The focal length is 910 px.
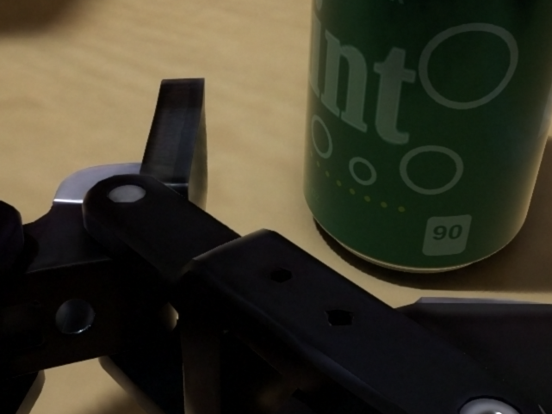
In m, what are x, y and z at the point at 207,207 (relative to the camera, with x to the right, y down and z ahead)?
(-0.017, 0.000, 0.233)

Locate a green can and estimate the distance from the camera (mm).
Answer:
(419,188), 192 mm

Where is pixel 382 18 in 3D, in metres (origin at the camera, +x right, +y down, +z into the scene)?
(0.020, -0.036, 0.169)

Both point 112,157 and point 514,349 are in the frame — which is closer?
point 514,349

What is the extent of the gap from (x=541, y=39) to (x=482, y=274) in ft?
0.219

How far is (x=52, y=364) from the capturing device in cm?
11.8

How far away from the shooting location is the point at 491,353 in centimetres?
9.6

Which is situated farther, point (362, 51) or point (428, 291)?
point (428, 291)

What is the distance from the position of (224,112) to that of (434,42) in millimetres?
105

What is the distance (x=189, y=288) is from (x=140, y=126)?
0.164 metres

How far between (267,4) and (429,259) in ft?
0.445

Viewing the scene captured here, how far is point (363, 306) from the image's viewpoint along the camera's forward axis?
91 mm

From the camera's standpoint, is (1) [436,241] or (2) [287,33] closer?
(1) [436,241]

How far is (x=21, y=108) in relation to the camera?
0.262 metres

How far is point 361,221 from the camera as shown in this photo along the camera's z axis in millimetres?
205

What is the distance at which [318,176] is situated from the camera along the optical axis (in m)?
0.210

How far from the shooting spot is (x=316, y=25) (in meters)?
0.189

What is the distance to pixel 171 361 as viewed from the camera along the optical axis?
12.3cm
